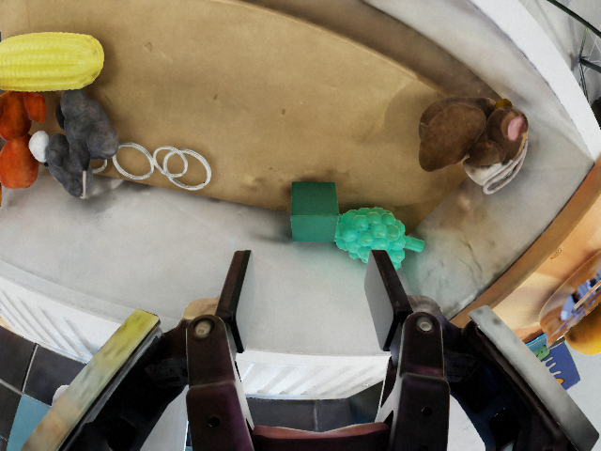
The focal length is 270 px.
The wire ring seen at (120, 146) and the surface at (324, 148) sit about 5 inches from each other.
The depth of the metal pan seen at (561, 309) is 4 inches.
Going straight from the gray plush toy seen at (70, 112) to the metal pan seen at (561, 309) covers 12 inches.
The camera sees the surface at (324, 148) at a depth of 6 inches.
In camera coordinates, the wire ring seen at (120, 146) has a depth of 5 inches.
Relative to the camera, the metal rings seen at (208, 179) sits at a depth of 6 inches.
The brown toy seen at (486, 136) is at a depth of 4 inches.
